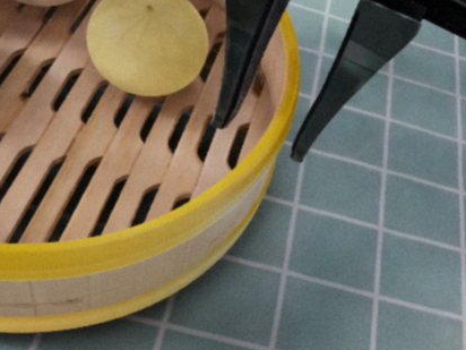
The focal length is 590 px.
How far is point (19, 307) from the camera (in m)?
0.217
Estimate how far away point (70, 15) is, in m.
0.298
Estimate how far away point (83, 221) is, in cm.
23.9
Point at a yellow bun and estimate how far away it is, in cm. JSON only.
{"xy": [167, 52], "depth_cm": 25.8}
